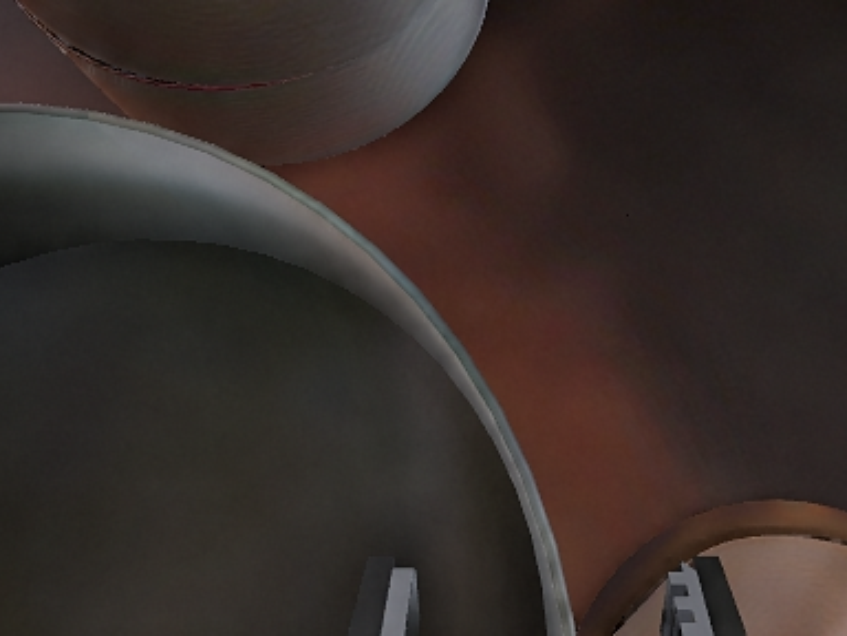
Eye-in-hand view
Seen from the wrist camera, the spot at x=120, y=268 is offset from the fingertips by 79 mm to the left.
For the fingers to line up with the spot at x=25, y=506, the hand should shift 90 mm to the left.
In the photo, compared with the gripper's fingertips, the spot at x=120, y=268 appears higher.
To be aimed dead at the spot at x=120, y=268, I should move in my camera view up.
